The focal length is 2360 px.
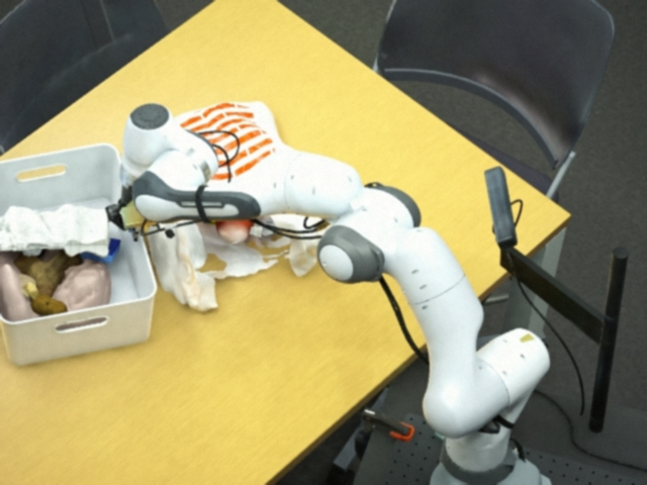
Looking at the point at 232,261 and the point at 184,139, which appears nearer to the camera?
the point at 184,139

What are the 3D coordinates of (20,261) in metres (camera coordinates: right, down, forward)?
(-0.574, 0.035, 4.472)

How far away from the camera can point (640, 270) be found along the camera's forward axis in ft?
19.435

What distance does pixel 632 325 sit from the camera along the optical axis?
581.7cm

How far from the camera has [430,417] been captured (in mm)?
4012

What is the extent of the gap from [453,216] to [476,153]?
176mm

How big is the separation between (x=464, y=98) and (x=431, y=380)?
230.8cm

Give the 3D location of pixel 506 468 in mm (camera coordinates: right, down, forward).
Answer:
(328, 404, 4214)

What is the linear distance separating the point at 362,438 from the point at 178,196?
660mm

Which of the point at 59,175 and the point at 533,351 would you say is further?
the point at 59,175

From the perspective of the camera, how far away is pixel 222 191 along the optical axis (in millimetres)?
4092

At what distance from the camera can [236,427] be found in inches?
172.80

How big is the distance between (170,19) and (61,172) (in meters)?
1.690

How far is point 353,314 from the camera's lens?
179.65 inches

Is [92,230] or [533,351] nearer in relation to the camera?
[533,351]

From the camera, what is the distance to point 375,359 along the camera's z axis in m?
4.503

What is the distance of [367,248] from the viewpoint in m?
3.973
